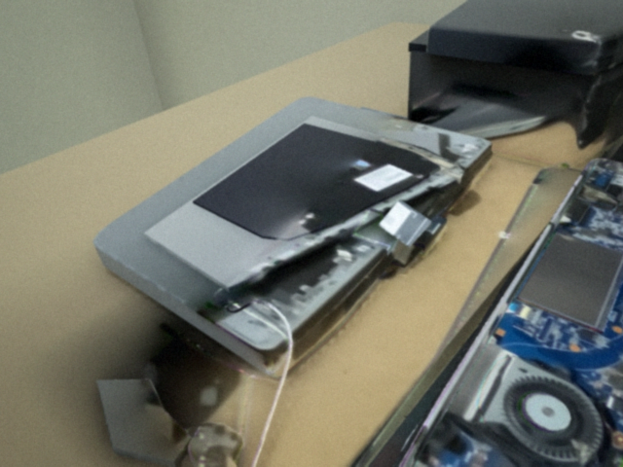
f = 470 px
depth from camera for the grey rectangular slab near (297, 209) Approximately 33.3cm.
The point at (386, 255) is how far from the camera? About 30.1cm from the camera.
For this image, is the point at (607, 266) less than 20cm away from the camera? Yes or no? no
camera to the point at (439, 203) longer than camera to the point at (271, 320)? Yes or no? yes
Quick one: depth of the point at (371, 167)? Approximately 37.2cm.
